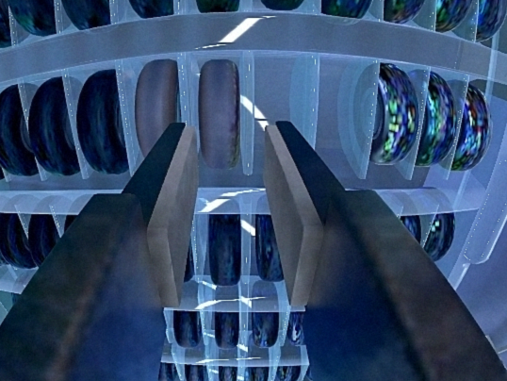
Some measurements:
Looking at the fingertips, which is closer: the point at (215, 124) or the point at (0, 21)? the point at (215, 124)
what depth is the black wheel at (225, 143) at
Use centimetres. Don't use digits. ten centimetres
